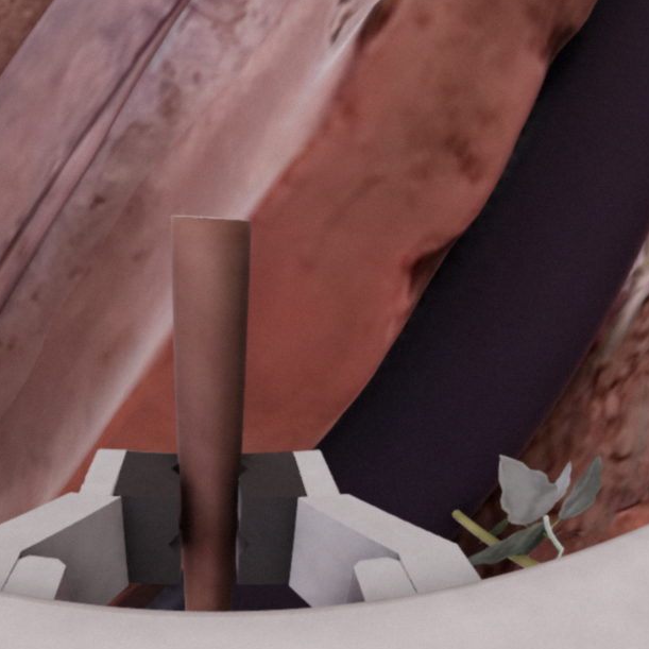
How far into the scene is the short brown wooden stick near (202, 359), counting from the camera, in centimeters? 7.2 centimetres
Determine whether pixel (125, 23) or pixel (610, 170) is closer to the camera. pixel (610, 170)
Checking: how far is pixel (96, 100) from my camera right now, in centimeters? 22.7 centimetres
